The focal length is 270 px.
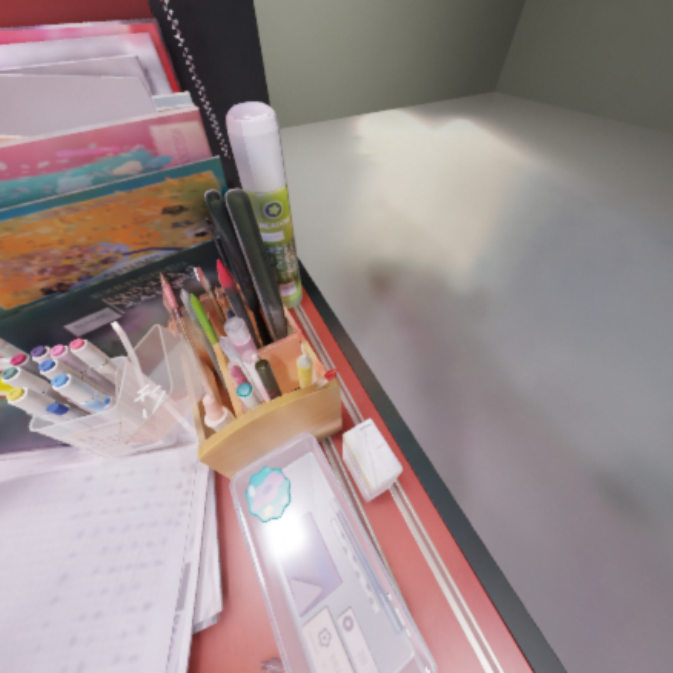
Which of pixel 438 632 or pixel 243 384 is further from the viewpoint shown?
pixel 438 632

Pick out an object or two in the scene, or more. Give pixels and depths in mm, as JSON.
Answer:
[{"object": "clear marker case", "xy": [126, 392], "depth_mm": 240}, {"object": "clear plastic storage box", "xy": [298, 517], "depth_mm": 233}, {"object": "wooden pen holder", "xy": [283, 377], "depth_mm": 318}, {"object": "small white box", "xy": [375, 469], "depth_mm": 229}, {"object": "pink book", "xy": [53, 169], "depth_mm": 162}]

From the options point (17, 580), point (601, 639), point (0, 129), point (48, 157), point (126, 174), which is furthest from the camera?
point (601, 639)

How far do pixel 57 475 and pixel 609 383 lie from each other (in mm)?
1722

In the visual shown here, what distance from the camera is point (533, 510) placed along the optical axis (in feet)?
3.07

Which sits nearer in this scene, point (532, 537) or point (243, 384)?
point (243, 384)

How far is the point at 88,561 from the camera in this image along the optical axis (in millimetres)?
243

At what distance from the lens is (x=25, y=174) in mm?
157

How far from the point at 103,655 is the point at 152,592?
1.63 inches

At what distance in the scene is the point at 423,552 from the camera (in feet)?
0.86

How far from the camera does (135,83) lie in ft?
0.78

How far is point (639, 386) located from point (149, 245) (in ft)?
5.77

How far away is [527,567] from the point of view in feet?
2.80

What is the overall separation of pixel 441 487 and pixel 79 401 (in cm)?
33.7

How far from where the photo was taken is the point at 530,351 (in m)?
1.30

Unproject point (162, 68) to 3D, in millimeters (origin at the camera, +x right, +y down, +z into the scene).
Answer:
(-172, -266, 248)

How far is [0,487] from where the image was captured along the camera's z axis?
281 mm

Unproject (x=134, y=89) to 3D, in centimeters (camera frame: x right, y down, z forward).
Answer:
(-19.2, -23.6, 23.9)
